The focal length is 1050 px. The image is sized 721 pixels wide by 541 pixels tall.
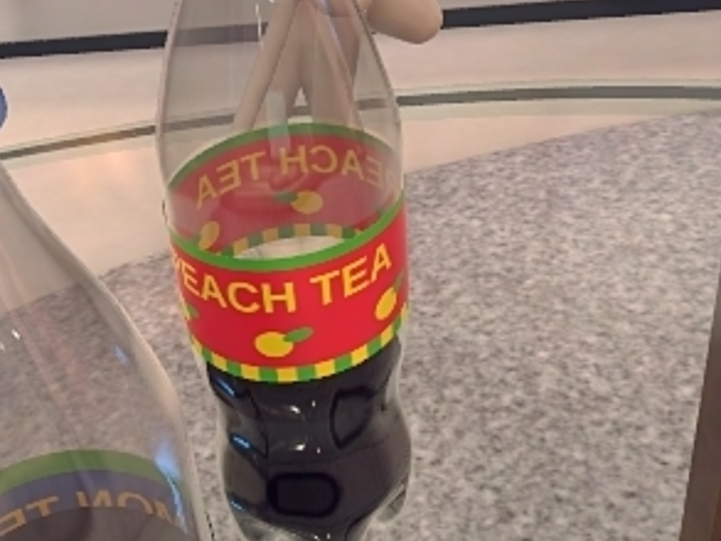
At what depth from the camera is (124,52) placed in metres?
1.60

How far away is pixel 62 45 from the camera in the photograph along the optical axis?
160.4 cm

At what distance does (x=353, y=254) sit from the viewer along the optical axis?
253 millimetres

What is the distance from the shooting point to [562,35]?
150.5 cm

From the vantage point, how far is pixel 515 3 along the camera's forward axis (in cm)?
152.7

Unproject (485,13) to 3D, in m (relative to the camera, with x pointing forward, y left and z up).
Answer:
(1.539, -0.175, 0.369)

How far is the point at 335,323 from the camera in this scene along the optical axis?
261mm

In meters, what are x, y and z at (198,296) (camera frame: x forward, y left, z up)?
(0.263, 0.041, -0.007)

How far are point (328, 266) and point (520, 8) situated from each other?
135.4 centimetres

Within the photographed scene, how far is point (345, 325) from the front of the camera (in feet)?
0.86

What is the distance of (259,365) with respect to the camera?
0.874 feet
